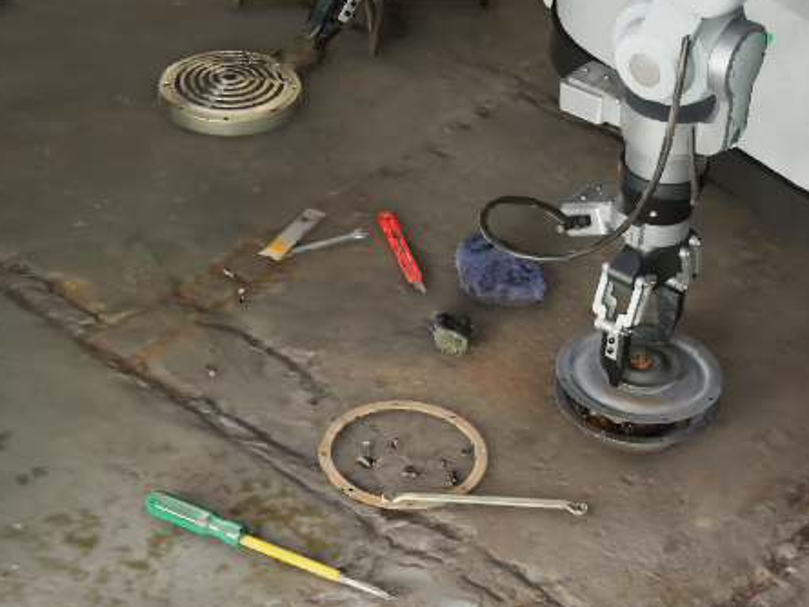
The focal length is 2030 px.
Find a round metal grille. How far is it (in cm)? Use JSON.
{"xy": [244, 117], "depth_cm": 204.2}
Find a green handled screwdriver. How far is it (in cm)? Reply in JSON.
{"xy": [164, 507], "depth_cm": 158.4}
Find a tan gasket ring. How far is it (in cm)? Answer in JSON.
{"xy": [468, 431], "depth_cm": 170.3}
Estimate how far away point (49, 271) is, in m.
1.853
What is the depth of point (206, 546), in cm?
158.1
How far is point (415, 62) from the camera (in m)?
2.178
